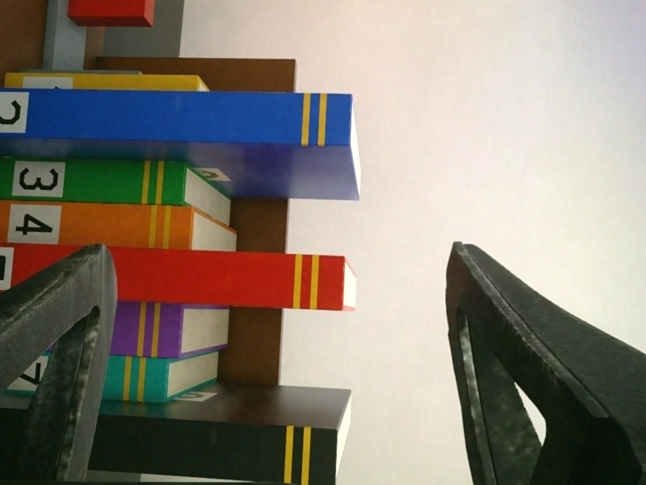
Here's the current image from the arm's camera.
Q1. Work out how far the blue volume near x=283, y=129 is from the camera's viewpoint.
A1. Close to 31.2 centimetres.

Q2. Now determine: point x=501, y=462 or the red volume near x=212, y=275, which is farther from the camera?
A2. The red volume near x=212, y=275 is more distant.

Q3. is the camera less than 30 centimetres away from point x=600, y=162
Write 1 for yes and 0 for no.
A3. 0

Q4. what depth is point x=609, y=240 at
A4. About 66.8 centimetres from the camera.

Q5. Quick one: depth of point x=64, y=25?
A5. Roughly 42.5 centimetres.

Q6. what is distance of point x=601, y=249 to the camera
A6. Point x=601, y=249 sits about 66.7 centimetres away.

